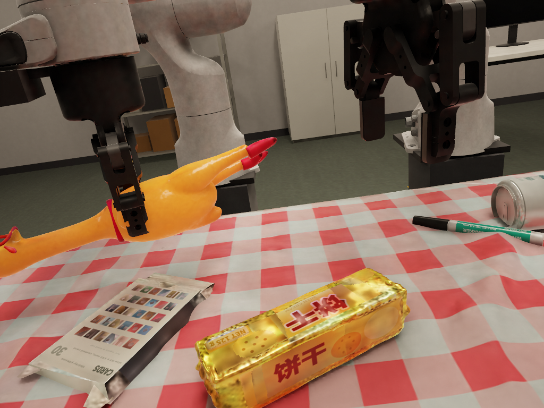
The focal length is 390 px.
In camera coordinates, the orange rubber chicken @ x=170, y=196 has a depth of 395 millimeters.
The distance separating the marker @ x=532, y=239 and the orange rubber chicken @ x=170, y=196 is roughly 402 millimeters.
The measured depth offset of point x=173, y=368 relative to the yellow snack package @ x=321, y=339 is 45 millimeters.
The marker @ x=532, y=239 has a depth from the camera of 445 millimeters.
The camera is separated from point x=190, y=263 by 515 millimeters.
